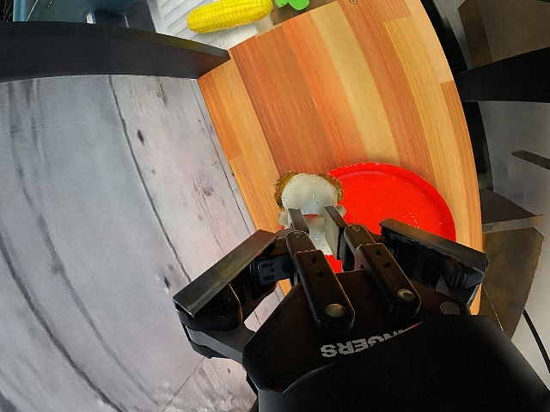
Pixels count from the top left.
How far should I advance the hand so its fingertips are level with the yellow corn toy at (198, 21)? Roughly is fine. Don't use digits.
four inches

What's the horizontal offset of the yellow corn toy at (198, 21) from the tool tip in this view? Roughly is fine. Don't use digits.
left by four inches

